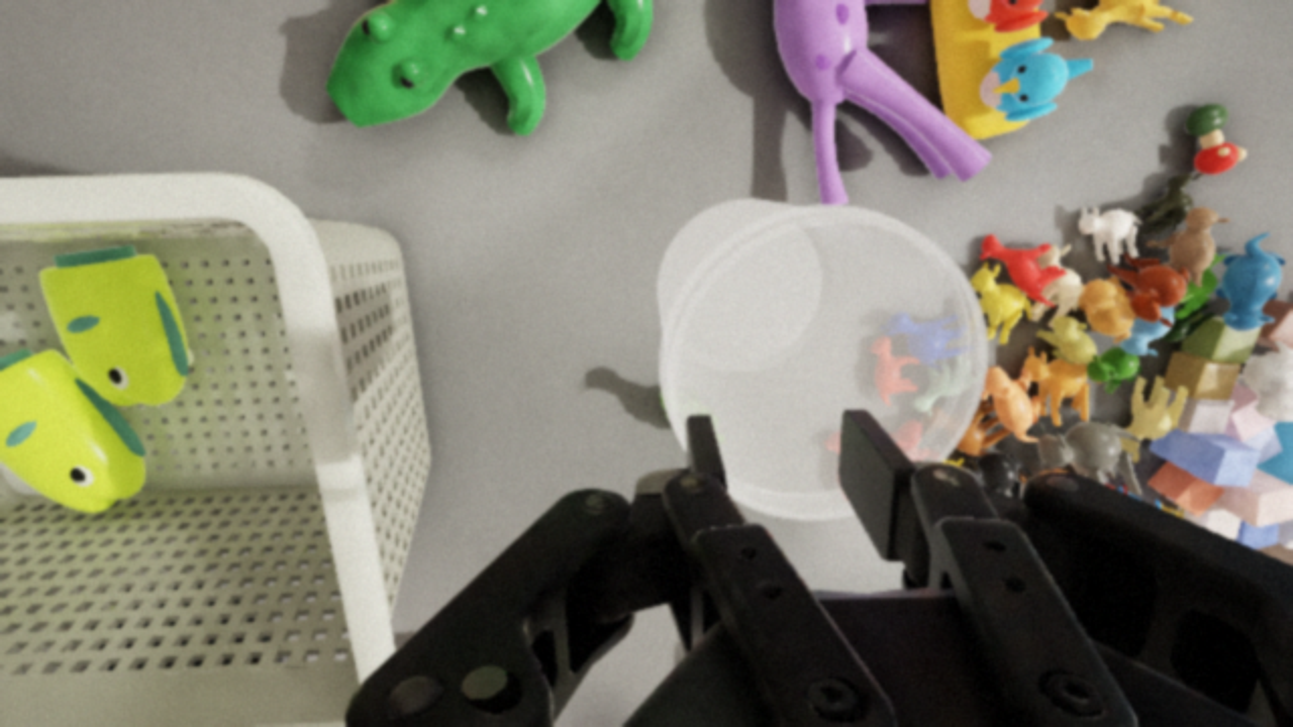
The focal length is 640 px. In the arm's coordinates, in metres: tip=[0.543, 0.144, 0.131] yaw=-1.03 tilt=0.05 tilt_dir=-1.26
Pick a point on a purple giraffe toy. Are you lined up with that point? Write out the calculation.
Purple giraffe toy: pixel (807, 29)
Where the gripper would land: (704, 312)
Offset right in the picture ≈ 0.037 m
Offset up in the picture ≈ 0.119 m
Picture right, in the arm's axes = (cos(yaw), sin(yaw)) = (cos(-1.03), sin(-1.03)) = (0.515, -0.857)
Picture up, in the arm's axes = (-sin(yaw), cos(yaw)) = (0.857, 0.515)
Move = offset right · picture right + offset up · picture up = 0.037 · (0.515, -0.857) + 0.119 · (0.857, 0.515) = (0.121, 0.030) m
Target = tip + move = (0.543, 0.144) + (0.121, 0.030) = (0.664, 0.174) m
Length of the move = √(0.121² + 0.030²) = 0.125 m
Lined up (within 0.02 m)? 0.125 ≥ 0.02, so no
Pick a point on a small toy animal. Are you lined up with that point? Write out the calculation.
Small toy animal: pixel (1031, 281)
Where the gripper would land: (704, 312)
Offset right in the picture ≈ 0.149 m
Offset up in the picture ≈ 0.013 m
Picture right, in the arm's axes = (cos(yaw), sin(yaw)) = (cos(-1.03), sin(-1.03)) = (0.515, -0.857)
Picture up, in the arm's axes = (-sin(yaw), cos(yaw)) = (0.857, 0.515)
Move = offset right · picture right + offset up · picture up = 0.149 · (0.515, -0.857) + 0.013 · (0.857, 0.515) = (0.088, -0.121) m
Target = tip + move = (0.543, 0.144) + (0.088, -0.121) = (0.631, 0.023) m
Length of the move = √(0.088² + (-0.121)²) = 0.150 m
Lined up (within 0.02 m)? 0.150 ≥ 0.02, so no
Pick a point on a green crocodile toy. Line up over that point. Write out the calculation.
Green crocodile toy: pixel (394, 79)
Where the gripper would land: (704, 312)
Offset right in the picture ≈ -0.124 m
Offset up in the picture ≈ 0.105 m
Picture right, in the arm's axes = (cos(yaw), sin(yaw)) = (cos(-1.03), sin(-1.03)) = (0.515, -0.857)
Picture up, in the arm's axes = (-sin(yaw), cos(yaw)) = (0.857, 0.515)
Move = offset right · picture right + offset up · picture up = -0.124 · (0.515, -0.857) + 0.105 · (0.857, 0.515) = (0.026, 0.160) m
Target = tip + move = (0.543, 0.144) + (0.026, 0.160) = (0.569, 0.304) m
Length of the move = √(0.026² + 0.160²) = 0.162 m
Lined up before the move (within 0.02 m)? 0.162 ≥ 0.02, so no
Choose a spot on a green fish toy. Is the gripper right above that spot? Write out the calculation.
Green fish toy: pixel (140, 362)
Where the gripper would land: (704, 312)
Offset right in the picture ≈ -0.245 m
Offset up in the picture ≈ -0.004 m
Picture right, in the arm's axes = (cos(yaw), sin(yaw)) = (cos(-1.03), sin(-1.03)) = (0.515, -0.857)
Picture up, in the arm's axes = (-sin(yaw), cos(yaw)) = (0.857, 0.515)
Move = offset right · picture right + offset up · picture up = -0.245 · (0.515, -0.857) + (-0.004) · (0.857, 0.515) = (-0.130, 0.208) m
Target = tip + move = (0.543, 0.144) + (-0.130, 0.208) = (0.413, 0.352) m
Length of the move = √((-0.130)² + 0.208²) = 0.245 m
Lined up (within 0.02 m)? 0.245 ≥ 0.02, so no
